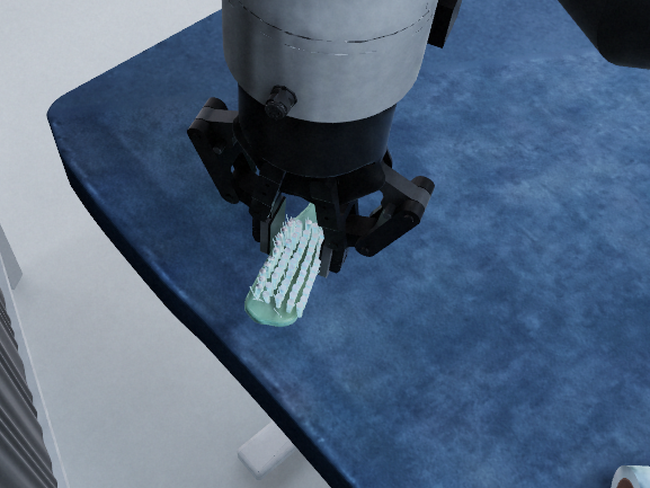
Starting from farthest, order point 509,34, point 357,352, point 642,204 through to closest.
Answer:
1. point 509,34
2. point 642,204
3. point 357,352

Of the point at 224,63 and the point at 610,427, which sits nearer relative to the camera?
the point at 610,427

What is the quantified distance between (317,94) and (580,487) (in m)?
0.328

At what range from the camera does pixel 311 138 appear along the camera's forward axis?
13.95 inches

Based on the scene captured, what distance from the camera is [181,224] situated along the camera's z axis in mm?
590

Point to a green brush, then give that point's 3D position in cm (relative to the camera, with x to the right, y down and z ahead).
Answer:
[284, 284], at (-2.4, 2.4, 47.2)

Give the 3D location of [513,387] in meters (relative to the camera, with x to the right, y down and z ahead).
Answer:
(0.126, 0.096, 0.541)

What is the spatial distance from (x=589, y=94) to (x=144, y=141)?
1.213 ft

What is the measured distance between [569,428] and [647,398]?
61mm

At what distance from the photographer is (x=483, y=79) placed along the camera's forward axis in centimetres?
68.4

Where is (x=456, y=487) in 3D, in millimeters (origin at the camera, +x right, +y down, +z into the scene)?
(82, 152, 504)

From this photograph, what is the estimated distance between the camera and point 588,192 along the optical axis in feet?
2.066

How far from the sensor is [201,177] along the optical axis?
61.2 cm

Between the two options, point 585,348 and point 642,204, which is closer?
point 585,348

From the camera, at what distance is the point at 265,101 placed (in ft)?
1.101

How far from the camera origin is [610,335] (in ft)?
1.857

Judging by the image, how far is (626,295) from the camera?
1.914 ft

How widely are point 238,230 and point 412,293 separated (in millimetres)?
134
